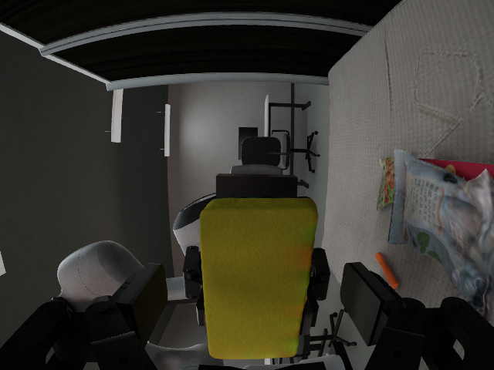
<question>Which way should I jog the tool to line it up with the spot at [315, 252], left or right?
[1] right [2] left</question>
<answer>[1]</answer>
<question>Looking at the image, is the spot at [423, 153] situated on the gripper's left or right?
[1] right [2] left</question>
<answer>[1]</answer>
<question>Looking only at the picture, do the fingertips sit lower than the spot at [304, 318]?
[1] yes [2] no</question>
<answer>[2]</answer>
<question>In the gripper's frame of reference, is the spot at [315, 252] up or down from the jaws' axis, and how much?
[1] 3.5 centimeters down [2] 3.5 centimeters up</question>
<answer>[1]</answer>
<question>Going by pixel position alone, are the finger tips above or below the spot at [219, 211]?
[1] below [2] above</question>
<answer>[1]</answer>
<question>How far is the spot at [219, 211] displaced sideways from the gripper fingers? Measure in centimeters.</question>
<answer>1.7 centimeters left</answer>
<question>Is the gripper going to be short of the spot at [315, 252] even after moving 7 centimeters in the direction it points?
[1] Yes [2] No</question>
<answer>[1]</answer>
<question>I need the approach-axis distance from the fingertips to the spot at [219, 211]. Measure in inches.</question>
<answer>0.3 inches</answer>
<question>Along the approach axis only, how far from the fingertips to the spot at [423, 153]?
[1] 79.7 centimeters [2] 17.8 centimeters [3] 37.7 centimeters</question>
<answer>[2]</answer>
